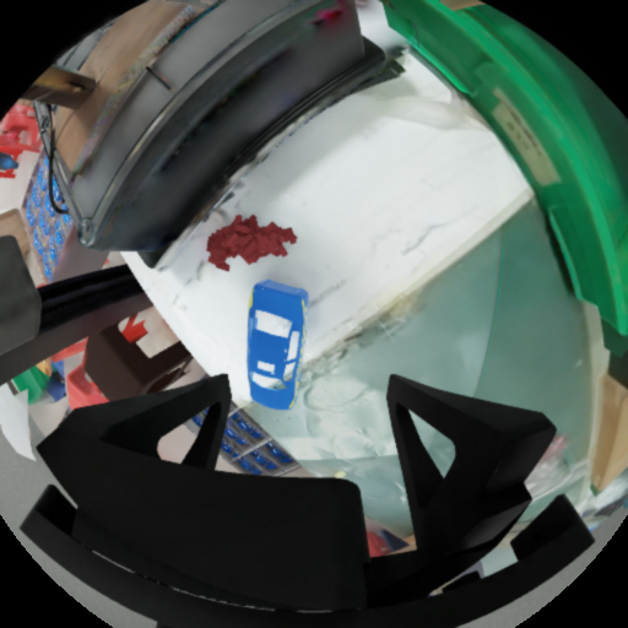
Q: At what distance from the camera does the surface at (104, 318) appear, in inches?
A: 18 inches
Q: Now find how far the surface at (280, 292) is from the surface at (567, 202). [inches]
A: 9 inches
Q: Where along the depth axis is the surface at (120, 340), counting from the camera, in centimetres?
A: 69 centimetres
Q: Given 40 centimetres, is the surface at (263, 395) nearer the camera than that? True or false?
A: true
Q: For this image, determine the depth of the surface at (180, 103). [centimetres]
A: 10 centimetres
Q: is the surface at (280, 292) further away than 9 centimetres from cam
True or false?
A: true
